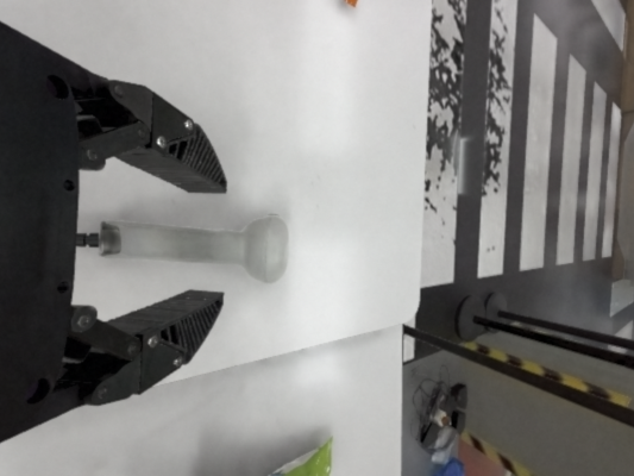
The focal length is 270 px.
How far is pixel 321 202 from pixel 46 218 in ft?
0.989

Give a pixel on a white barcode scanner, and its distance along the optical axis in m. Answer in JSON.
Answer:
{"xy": [255, 249], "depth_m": 0.228}

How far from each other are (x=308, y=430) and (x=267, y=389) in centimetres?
10.8

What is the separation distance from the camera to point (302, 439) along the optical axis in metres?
0.406

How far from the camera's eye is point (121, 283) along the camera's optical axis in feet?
0.792

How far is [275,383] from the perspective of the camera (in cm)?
37.7

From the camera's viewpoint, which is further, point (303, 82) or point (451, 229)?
point (451, 229)

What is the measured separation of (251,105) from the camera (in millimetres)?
297

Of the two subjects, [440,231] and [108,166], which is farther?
[440,231]

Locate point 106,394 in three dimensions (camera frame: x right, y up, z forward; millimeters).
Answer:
(-72, -53, 93)

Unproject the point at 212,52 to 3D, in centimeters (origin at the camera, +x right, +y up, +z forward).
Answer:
(-10.4, 18.5, 27.3)

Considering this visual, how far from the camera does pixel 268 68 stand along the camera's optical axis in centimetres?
30.6

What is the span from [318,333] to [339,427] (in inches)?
8.06

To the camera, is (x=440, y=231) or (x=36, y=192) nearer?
(x=36, y=192)

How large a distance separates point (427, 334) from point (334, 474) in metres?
1.097

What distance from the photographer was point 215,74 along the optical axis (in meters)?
0.276

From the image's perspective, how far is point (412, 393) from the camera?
1701 millimetres

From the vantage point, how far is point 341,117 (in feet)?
1.196
